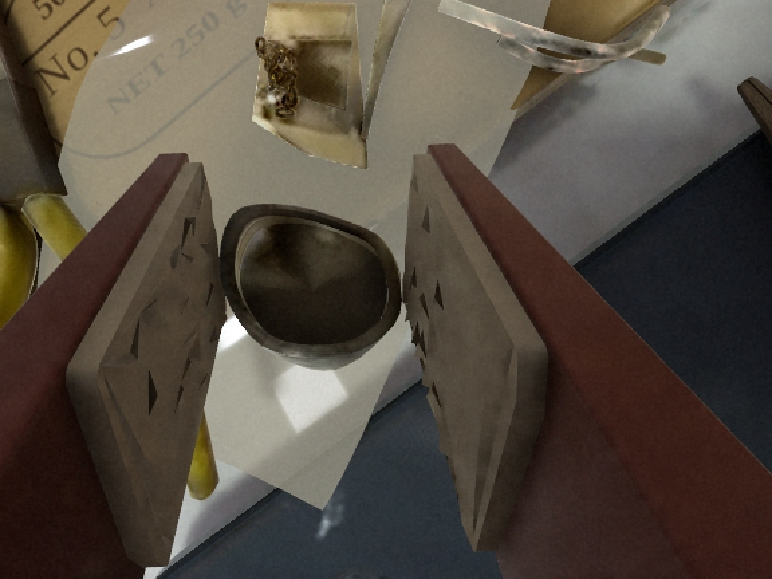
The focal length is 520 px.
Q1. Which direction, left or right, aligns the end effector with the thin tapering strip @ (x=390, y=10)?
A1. right

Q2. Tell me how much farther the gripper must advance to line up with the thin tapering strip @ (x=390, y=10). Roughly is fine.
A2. 7 centimetres

